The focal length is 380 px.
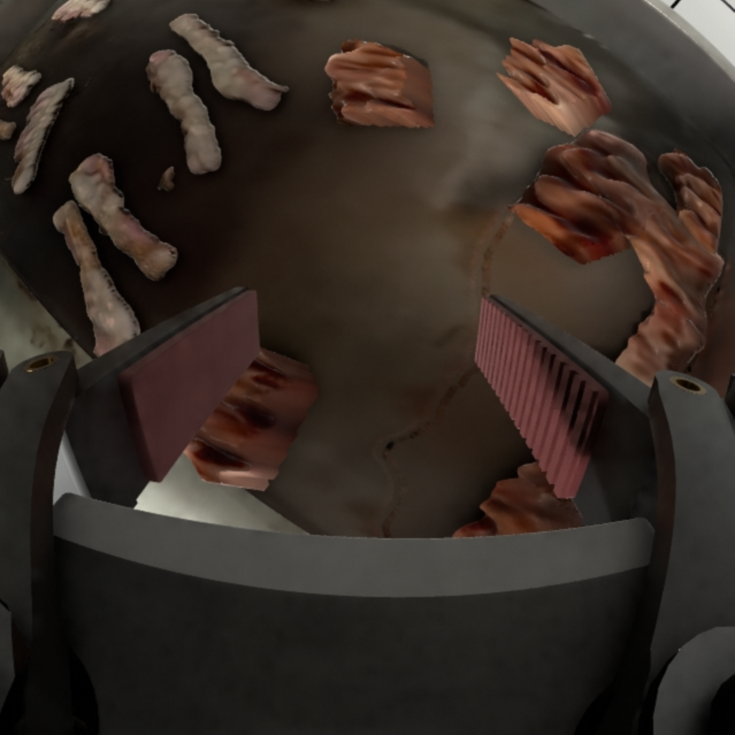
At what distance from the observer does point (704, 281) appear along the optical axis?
0.207 m

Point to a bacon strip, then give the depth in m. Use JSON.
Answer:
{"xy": [38, 136], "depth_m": 0.214}

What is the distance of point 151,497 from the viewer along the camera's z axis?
232 mm

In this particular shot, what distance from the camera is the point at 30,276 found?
0.223m

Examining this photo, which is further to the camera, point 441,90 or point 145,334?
point 441,90

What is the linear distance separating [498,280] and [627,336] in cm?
10.4

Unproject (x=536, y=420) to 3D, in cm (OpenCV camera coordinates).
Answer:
(3.4, 1.1, 7.1)

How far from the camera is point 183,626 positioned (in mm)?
17

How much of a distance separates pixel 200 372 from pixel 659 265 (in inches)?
11.02

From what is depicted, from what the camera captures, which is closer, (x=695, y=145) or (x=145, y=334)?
(x=145, y=334)

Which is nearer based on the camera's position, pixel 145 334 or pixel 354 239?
pixel 145 334

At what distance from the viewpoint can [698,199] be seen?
20.2 centimetres

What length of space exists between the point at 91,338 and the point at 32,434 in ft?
0.856

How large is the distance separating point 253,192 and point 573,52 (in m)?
0.284

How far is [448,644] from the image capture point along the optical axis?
17 millimetres

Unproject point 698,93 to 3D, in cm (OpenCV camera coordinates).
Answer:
(30.6, -25.2, 18.6)

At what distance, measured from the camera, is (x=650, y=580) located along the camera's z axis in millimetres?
17

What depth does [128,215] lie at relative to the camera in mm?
216
